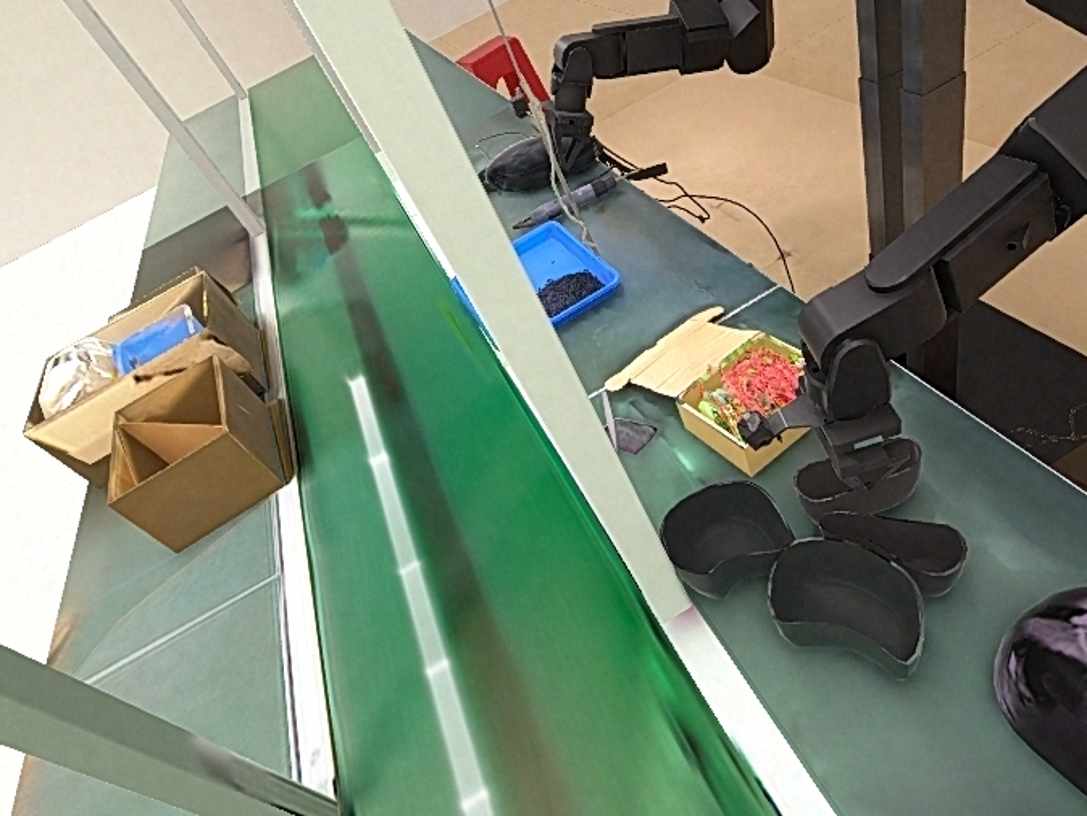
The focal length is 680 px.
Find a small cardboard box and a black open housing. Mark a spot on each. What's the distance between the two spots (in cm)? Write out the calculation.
Small cardboard box: at (168, 452), depth ≈ 123.5 cm
Black open housing: at (845, 576), depth ≈ 71.0 cm
Gap in the image plane ≈ 106.4 cm
Depth gap = 123.5 − 71.0 = 52.5 cm
Straight-line distance = √(gap in the image plane² + depth gap²) = √(106.4² + 52.5²) = 118.6 cm
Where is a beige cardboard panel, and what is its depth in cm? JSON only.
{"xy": [699, 347], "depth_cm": 99.9}
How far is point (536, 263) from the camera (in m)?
1.37
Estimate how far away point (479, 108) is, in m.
2.14
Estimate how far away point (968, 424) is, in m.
0.80
